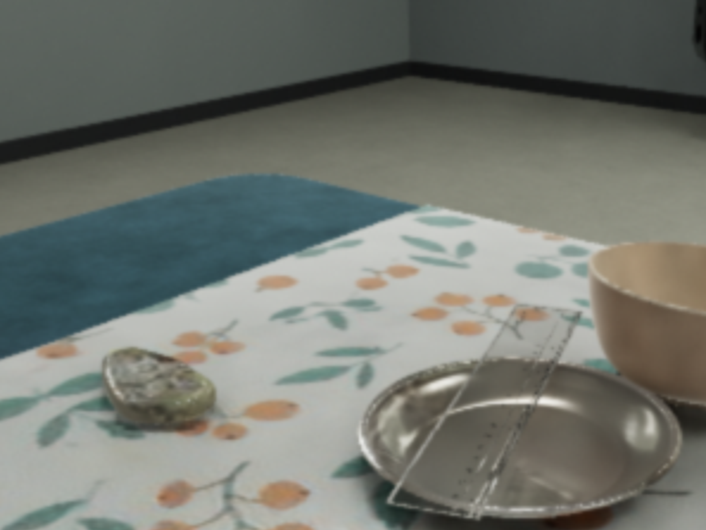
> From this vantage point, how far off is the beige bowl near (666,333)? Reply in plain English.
That's 17.4 in.
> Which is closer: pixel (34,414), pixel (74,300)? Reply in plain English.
Looks like pixel (34,414).
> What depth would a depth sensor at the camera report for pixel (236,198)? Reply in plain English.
Around 34.1 in.
